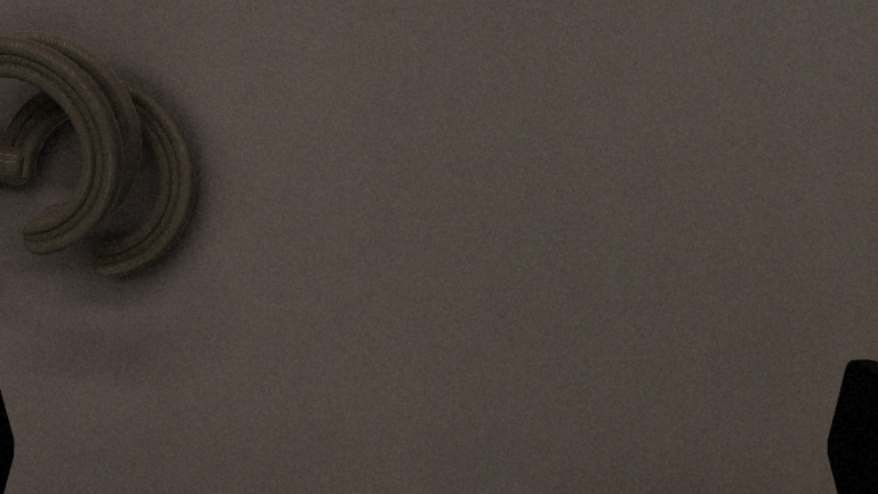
<question>In this wrist-cam shot, is the surface at (113, 153) right of the fingers?</question>
<answer>No.</answer>
<question>how far till the fingertips are even with the surface at (113, 153)
I need it in cm. Digits only.</question>
<answer>17.2</answer>
<question>fingertips—the surface at (41, 116) distance? I need it in cm. Digits only.</question>
<answer>24.9</answer>
<question>Should the end effector go left or right so it's aligned with the surface at (118, 264)?</question>
<answer>left</answer>
